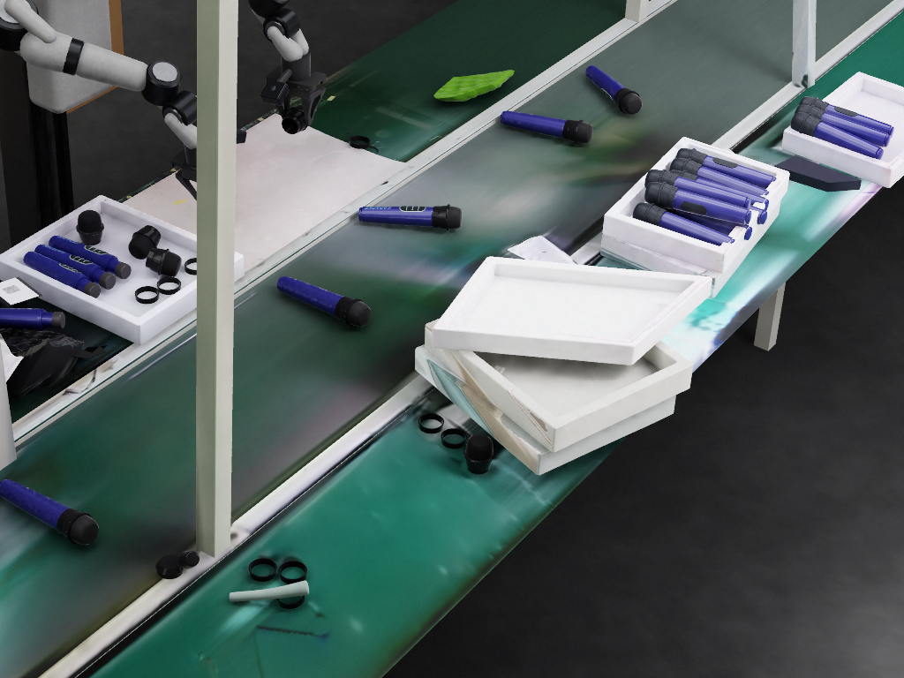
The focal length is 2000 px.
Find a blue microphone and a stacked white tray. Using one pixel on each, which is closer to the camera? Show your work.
Blue microphone: pixel (448, 216), depth ≈ 385.4 cm
Stacked white tray: pixel (529, 317), depth ≈ 338.1 cm
Comparison: 338.1 < 385.4
Answer: stacked white tray
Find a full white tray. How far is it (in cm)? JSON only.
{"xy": [695, 221], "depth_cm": 379.6}
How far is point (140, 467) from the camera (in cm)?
326.3
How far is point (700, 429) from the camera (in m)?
4.601
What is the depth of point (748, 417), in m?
4.647
